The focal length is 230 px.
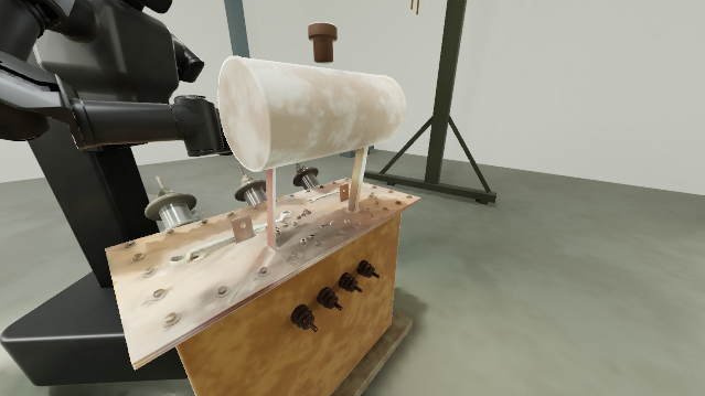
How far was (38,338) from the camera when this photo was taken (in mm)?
695

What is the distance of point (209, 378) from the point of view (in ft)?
1.381

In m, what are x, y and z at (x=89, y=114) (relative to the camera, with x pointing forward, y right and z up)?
(0.370, -0.434, 0.139)

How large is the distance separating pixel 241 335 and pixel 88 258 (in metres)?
0.854

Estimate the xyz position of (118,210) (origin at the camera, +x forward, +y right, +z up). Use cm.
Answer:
(78.7, -82.0, -4.2)

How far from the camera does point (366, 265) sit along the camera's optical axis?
2.287 ft

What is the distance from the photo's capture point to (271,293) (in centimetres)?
48.1

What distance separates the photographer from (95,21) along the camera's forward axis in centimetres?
53.8

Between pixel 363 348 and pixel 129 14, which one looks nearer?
pixel 129 14

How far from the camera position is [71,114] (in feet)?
1.097

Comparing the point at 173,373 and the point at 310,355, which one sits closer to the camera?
the point at 310,355

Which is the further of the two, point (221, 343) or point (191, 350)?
point (221, 343)

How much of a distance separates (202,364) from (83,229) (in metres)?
0.808

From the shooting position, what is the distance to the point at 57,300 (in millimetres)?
826

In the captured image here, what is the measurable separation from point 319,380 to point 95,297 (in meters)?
0.893

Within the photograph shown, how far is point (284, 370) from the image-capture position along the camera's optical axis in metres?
0.571

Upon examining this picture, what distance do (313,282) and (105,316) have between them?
79.3cm
